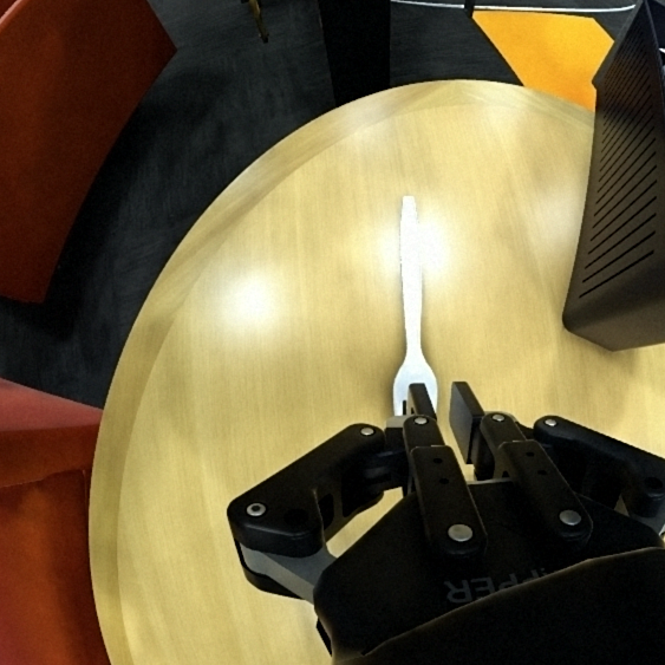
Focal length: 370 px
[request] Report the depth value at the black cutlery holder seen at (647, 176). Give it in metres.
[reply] about 0.12 metres
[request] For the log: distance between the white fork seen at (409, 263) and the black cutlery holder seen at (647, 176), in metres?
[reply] about 0.15 metres
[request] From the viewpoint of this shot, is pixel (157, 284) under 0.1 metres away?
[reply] no
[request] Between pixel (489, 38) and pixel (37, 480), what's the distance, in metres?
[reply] about 1.55 metres
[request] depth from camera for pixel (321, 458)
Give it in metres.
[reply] about 0.10 metres
